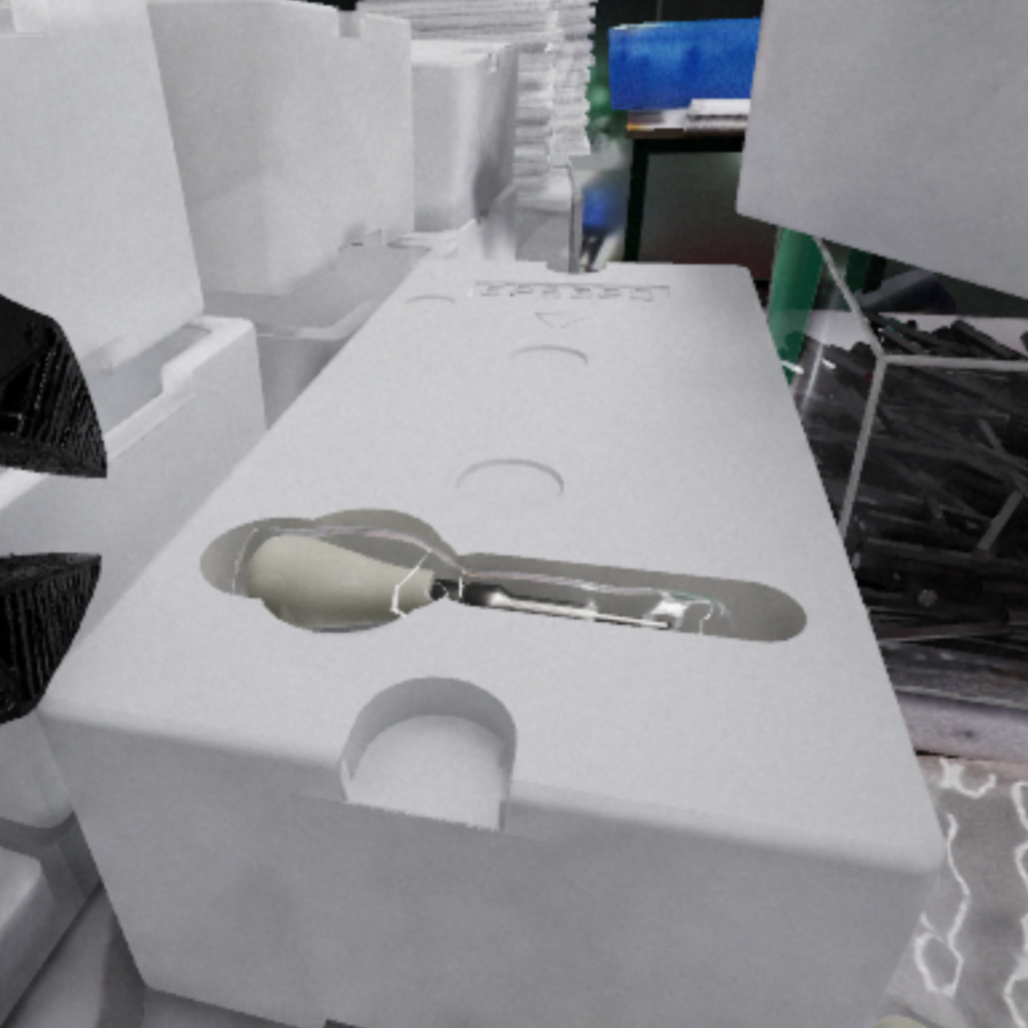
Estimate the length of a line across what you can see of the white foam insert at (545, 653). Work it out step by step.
Physical size ≈ 16.4 cm
Opposite edges: (160, 551), (913, 751)
Apparent size = √((913 - 160)² + (751 - 551)²) = 779 px
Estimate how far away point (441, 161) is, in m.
0.48
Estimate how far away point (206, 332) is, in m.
0.31
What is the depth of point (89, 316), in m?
0.24
